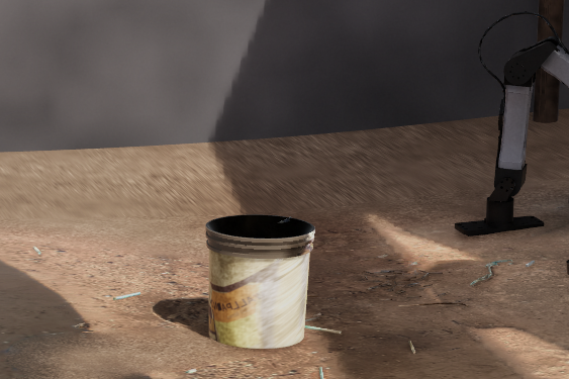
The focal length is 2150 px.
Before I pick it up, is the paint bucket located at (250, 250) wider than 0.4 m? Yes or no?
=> No.
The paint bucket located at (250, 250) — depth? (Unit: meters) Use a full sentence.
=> From the lens, the paint bucket located at (250, 250) is about 4.2 m away.
